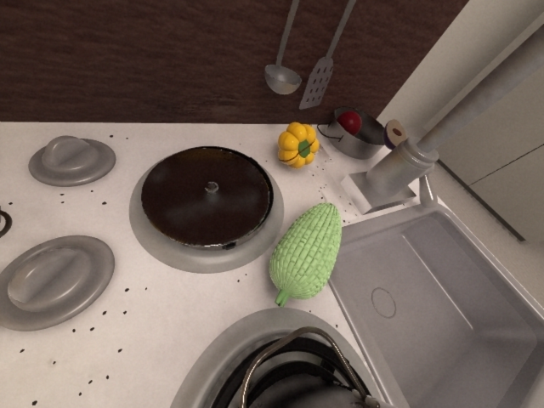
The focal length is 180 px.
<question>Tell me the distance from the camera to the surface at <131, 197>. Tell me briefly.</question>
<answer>Estimated at 0.142m.</answer>
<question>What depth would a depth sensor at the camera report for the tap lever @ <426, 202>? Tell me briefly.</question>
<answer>Depth: 0.217m.</answer>
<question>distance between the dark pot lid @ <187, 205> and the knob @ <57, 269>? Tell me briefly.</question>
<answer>roughly 0.075m</answer>
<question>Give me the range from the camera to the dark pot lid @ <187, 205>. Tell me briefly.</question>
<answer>Roughly 0.132m from the viewpoint.</answer>
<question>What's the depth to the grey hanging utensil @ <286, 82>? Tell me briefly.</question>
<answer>I'd say 0.201m.</answer>
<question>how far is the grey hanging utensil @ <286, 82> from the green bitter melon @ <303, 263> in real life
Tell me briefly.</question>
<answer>~0.194m</answer>
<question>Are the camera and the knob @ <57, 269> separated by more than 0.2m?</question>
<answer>no</answer>
